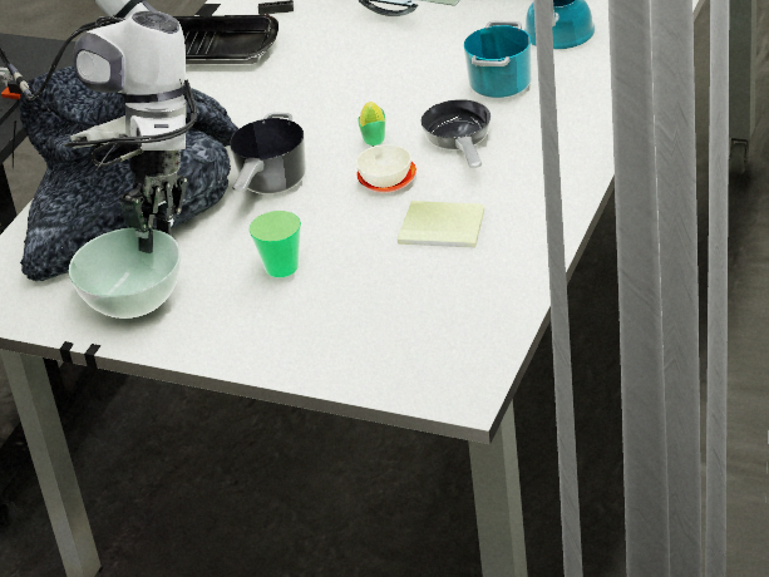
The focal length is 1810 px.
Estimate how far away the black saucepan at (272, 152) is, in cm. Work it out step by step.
True size ~ 11.5 cm
Opposite edges: (232, 155), (304, 151)
Size in the image = sqrt((304 - 232)**2 + (155 - 151)**2) = 72 px
Depth = focal length * true size / size in the image = 1810 * 11.5 / 72 = 289.1 cm
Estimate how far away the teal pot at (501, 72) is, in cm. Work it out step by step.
True size ~ 11.0 cm
Opposite edges: (465, 58), (531, 58)
Size in the image = 531 - 465 = 66 px
Depth = focal length * true size / size in the image = 1810 * 11.0 / 66 = 301.7 cm
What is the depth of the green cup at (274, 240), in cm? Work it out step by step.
True size ~ 10.0 cm
Opposite edges: (274, 210), (274, 277)
Size in the image = 277 - 210 = 67 px
Depth = focal length * true size / size in the image = 1810 * 10.0 / 67 = 270.1 cm
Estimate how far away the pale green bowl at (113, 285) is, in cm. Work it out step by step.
True size ~ 16.6 cm
Opposite edges: (68, 273), (179, 273)
Size in the image = 179 - 68 = 111 px
Depth = focal length * true size / size in the image = 1810 * 16.6 / 111 = 270.7 cm
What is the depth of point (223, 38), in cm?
331.4
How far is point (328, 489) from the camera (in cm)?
341.4
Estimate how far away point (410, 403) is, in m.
2.441
